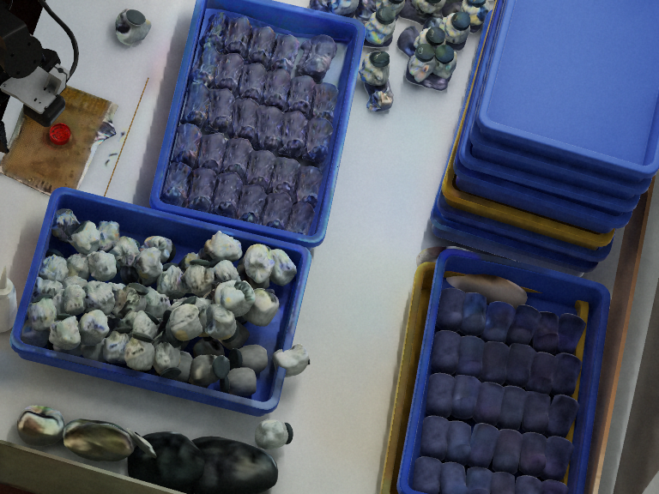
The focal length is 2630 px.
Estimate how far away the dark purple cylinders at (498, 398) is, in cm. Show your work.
True size ≈ 20.8 cm
Edges: (428, 389), (579, 409)
Apparent size = √((579 - 428)² + (409 - 389)²) = 152 px
Depth = focal length × true size / apparent size = 2630 × 20.8 / 152 = 359.9 cm
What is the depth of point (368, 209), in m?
3.767
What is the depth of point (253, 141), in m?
3.774
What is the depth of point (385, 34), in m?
3.847
